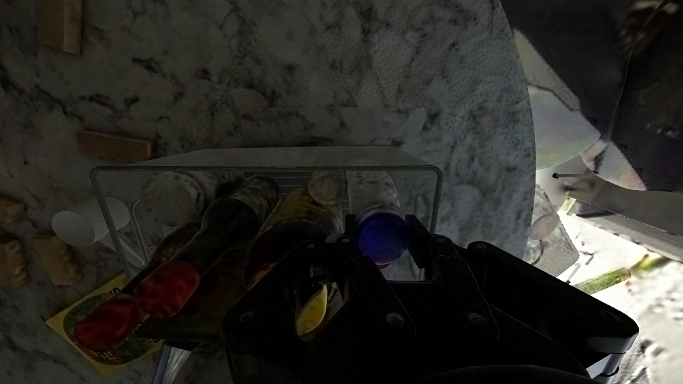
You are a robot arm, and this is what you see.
[request] Tell me the distance from the camera to pixel x=601, y=84. No need to be exact.
[reply] 52 centimetres
[request] What is the direct line distance between the bottle near x=227, y=234 and pixel x=308, y=52? No need to be exact.
[reply] 21 centimetres
[request] What's the distance between pixel x=288, y=347 and pixel x=133, y=30? No need to be exact.
[reply] 34 centimetres
[request] Of pixel x=575, y=61 and the bottle near x=227, y=234, which lies nearer to the camera?
[reply] The bottle near x=227, y=234
[request] What's the distance to pixel x=257, y=225 from the camera position? No need to be exact.
[reply] 21 centimetres
[request] Is pixel x=368, y=262 at a shallower depth than pixel x=288, y=347? (yes/no)
[reply] No
[request] What is the depth value of pixel x=308, y=52? No need to be exact.
[reply] 25 centimetres
[request] what is distance of pixel x=133, y=30 to the camera
No need to be exact.
[reply] 24 centimetres
